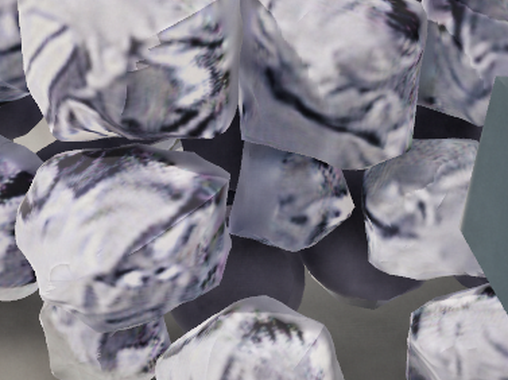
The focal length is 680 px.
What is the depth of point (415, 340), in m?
0.157
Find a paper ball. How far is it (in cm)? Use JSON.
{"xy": [111, 42], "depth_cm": 11.2}
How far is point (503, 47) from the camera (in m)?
0.139
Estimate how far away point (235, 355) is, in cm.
12.9
